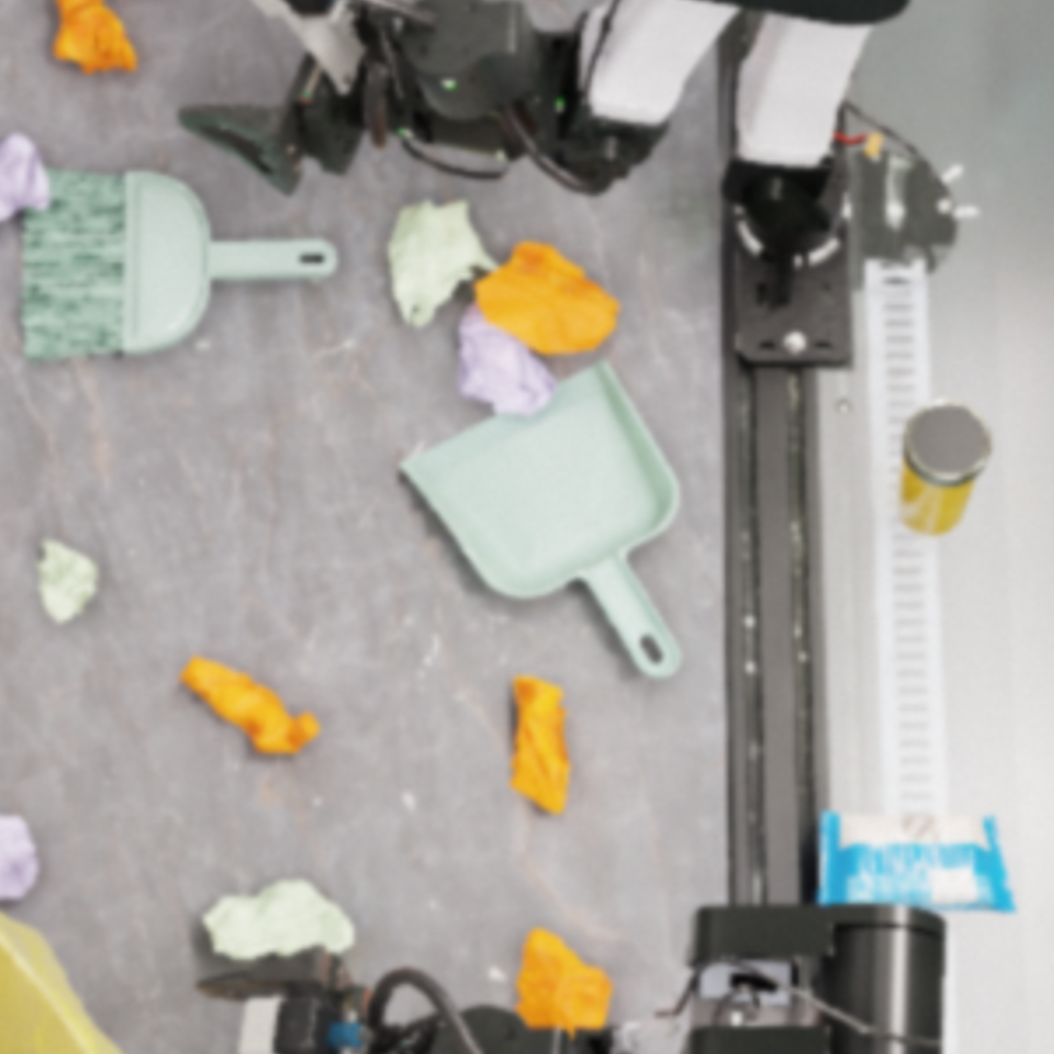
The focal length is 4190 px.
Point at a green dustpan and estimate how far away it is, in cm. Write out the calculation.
Location: (548, 516)
Edge pixels: (497, 591), (678, 483)
Span in the image = sqrt((678 - 497)**2 + (591 - 483)**2) = 211 px
Physical span ~ 13.0 cm
Depth = focal length * physical span / span in the image = 4190 * 13.0 / 211 = 258.2 cm
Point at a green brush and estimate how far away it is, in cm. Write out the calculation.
Location: (176, 246)
Edge pixels: (25, 266), (335, 266)
Span in the image = 335 - 25 = 310 px
Physical span ~ 19.4 cm
Depth = focal length * physical span / span in the image = 4190 * 19.4 / 310 = 262.2 cm
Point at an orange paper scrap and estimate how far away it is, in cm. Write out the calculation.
Location: (537, 758)
Edge pixels: (539, 804), (544, 683)
Span in the image = sqrt((544 - 539)**2 + (804 - 683)**2) = 121 px
Physical span ~ 7.2 cm
Depth = focal length * physical span / span in the image = 4190 * 7.2 / 121 = 249.3 cm
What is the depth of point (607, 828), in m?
2.48
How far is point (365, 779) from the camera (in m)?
2.49
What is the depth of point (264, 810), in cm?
247.7
